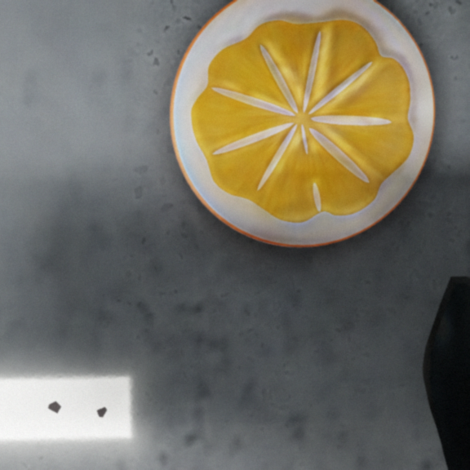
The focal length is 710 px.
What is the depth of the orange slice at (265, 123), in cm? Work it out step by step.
Real size ≈ 5.6 cm
Edge pixels: (169, 123), (434, 123)
Size in the image = 434 − 169 = 265 px
Depth = focal length × real size / size in the image = 710 × 5.6 / 265 = 15.0 cm
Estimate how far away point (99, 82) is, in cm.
15.1
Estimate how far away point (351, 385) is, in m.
0.157
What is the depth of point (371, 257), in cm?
15.5
